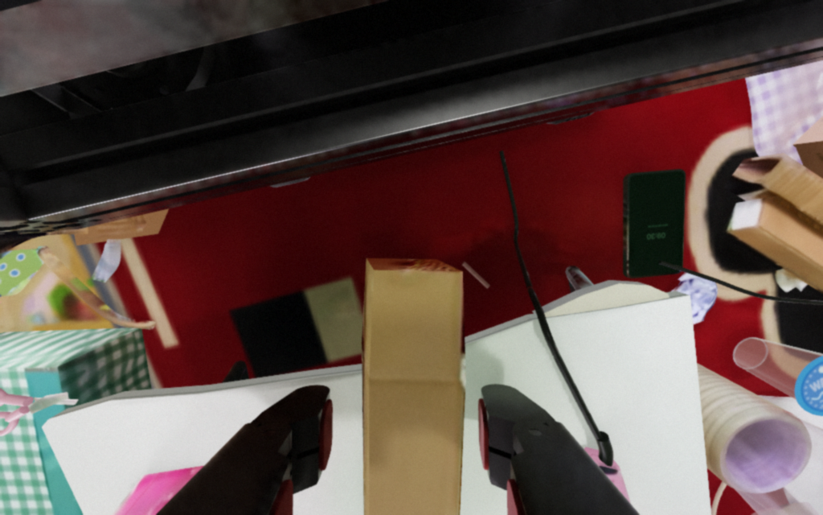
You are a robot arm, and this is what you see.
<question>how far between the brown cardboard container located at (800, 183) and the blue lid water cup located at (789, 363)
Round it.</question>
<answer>23cm</answer>
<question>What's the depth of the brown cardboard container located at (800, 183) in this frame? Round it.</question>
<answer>36cm</answer>
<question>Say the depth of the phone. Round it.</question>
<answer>40cm</answer>
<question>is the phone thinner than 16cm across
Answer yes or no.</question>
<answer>yes</answer>
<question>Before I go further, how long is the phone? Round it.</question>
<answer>14cm</answer>
